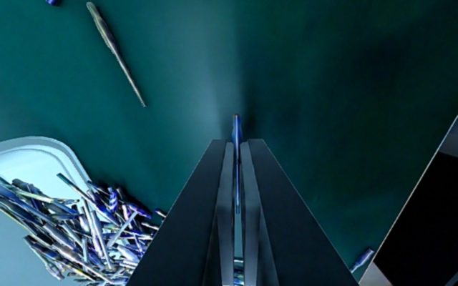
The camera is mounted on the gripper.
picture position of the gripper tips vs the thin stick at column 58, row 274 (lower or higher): higher
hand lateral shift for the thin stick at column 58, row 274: left by 14.6 centimeters
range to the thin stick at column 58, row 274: 12.0 centimeters
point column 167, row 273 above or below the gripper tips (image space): below
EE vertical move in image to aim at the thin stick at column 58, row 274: down
